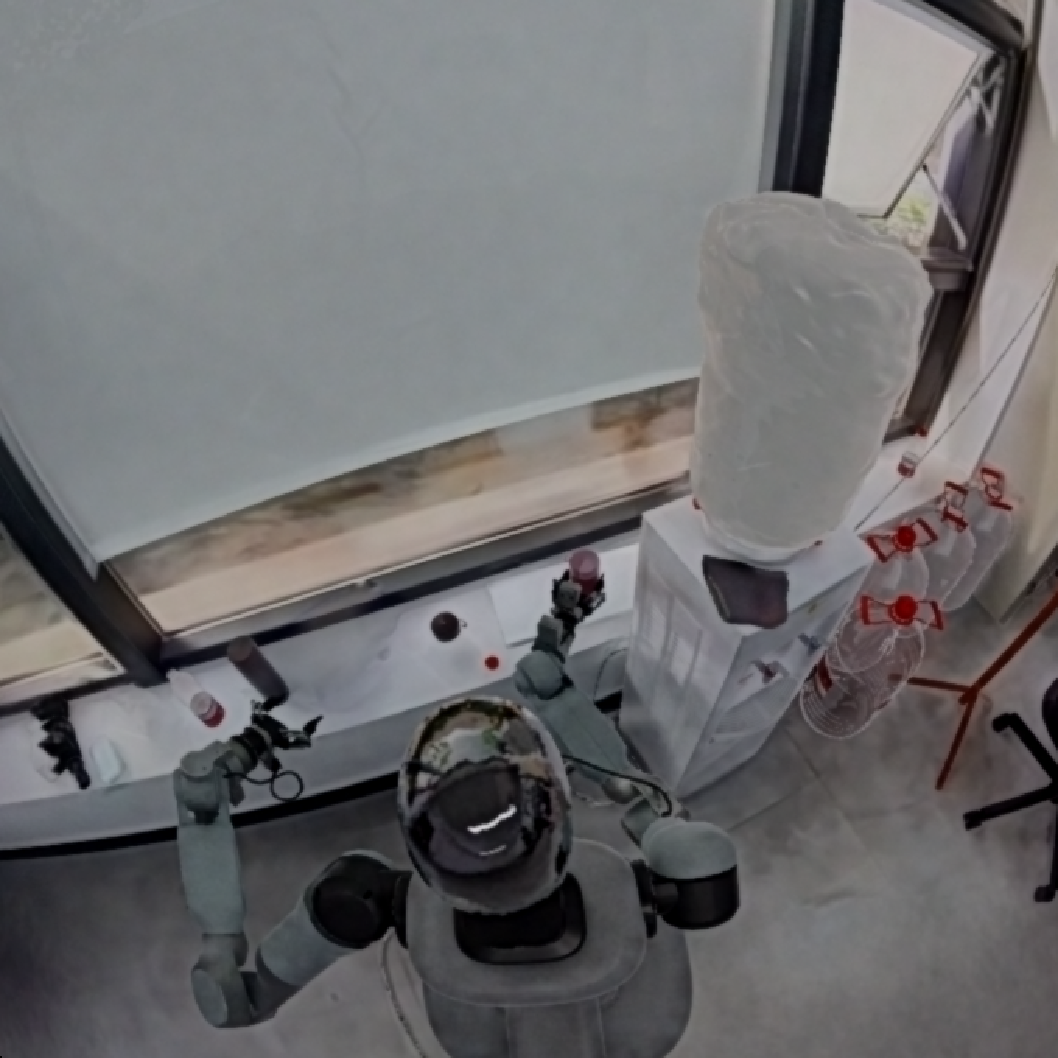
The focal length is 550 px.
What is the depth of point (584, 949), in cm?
44.0
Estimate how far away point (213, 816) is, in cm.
63.6
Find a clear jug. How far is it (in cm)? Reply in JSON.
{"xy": [870, 630], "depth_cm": 119.9}
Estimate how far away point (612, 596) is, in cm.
132.9
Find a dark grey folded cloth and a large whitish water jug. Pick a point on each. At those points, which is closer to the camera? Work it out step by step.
Dark grey folded cloth: pixel (739, 584), depth ≈ 77.3 cm
Large whitish water jug: pixel (823, 294), depth ≈ 47.2 cm
Depths: 47.2 < 77.3
Closer: large whitish water jug
